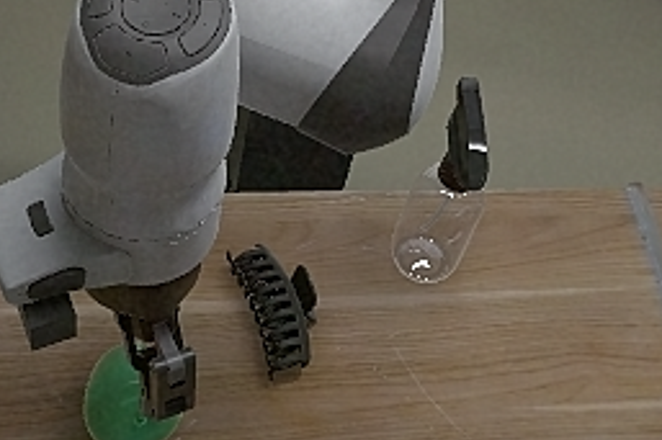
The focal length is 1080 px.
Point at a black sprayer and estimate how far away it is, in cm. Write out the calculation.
Pixel: (472, 171)
Edge pixels: (463, 77), (463, 192)
Apparent size = 192 - 77 = 115 px
Physical size ≈ 9.3 cm
Depth = focal length * physical size / apparent size = 1080 * 9.3 / 115 = 87.3 cm
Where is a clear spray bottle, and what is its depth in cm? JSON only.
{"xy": [428, 235], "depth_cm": 87.3}
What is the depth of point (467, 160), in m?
0.806
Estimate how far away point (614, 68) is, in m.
2.428
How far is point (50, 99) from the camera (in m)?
2.093
